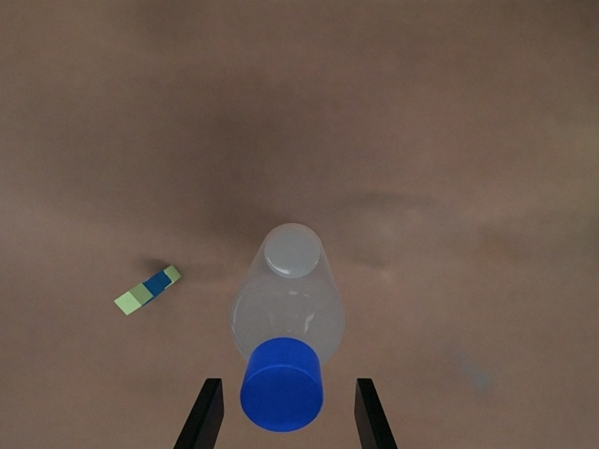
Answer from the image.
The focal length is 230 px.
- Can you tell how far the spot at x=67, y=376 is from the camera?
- 34.1 centimeters
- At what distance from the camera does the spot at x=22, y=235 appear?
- 29.6 centimeters
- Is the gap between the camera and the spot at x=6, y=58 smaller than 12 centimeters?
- No
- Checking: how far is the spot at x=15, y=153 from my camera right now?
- 27.4 centimeters
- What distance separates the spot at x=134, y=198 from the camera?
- 28.7 centimeters
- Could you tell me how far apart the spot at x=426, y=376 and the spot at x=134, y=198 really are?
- 48.2 centimeters
